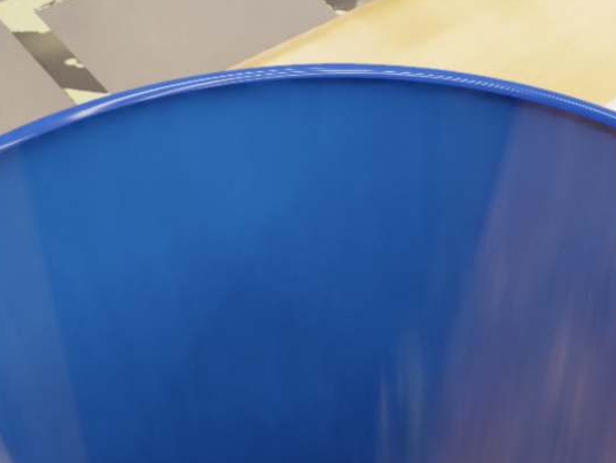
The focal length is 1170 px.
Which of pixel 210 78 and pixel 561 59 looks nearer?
pixel 210 78

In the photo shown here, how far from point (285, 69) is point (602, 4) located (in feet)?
0.648

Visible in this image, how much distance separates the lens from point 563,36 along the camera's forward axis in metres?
0.281

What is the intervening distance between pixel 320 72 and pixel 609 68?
17.8 centimetres

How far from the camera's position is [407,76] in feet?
0.360

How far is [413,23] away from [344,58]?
21 millimetres

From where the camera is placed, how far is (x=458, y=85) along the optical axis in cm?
10.9

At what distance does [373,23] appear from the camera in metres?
0.284

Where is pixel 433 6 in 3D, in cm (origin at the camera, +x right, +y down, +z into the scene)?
(3.1, -5.5, 28.8)

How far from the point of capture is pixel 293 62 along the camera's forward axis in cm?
27.5

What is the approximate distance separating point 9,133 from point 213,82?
0.063ft

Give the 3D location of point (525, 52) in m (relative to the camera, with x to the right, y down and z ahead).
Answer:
(0.051, -0.042, 0.277)

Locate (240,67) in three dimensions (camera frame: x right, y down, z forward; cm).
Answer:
(-1.6, -3.8, 27.4)

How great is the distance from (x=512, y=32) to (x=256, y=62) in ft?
0.202

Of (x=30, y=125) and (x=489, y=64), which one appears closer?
(x=30, y=125)

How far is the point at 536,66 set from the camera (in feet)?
0.898

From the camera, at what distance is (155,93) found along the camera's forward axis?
10.8 cm

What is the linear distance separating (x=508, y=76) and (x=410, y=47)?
0.080 feet

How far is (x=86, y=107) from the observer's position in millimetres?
106

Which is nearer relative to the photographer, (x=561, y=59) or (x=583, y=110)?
(x=583, y=110)

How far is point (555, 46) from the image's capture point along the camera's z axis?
27.8 cm
